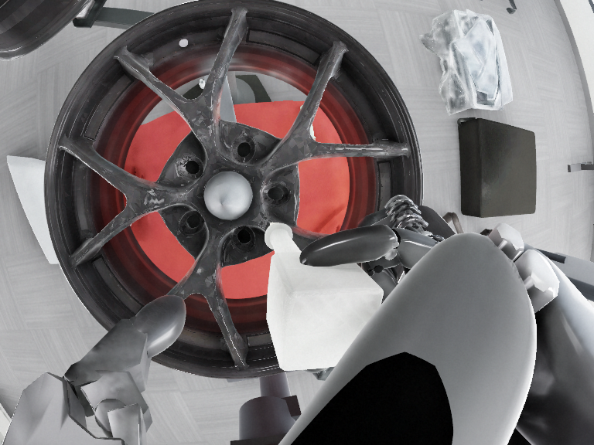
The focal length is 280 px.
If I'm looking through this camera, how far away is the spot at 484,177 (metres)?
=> 1.271 meters.
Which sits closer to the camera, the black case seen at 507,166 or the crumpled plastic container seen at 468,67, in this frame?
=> The crumpled plastic container.
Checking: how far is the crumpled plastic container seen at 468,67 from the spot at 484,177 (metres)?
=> 0.602 meters.
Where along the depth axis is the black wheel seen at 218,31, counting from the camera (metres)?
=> 0.263 meters.
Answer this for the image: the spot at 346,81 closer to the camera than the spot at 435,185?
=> Yes.
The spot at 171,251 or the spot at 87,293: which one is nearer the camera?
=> The spot at 87,293.
